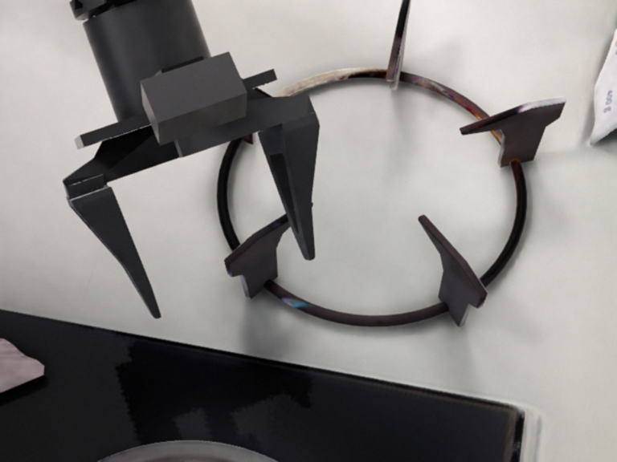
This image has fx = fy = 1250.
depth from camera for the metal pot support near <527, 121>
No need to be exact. 78 cm
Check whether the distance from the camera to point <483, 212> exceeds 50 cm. yes
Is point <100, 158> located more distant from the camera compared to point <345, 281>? no
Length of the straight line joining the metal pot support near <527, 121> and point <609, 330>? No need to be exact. 14 cm
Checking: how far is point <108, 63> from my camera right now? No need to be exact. 63 cm
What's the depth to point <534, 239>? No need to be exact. 79 cm
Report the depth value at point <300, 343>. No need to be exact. 75 cm
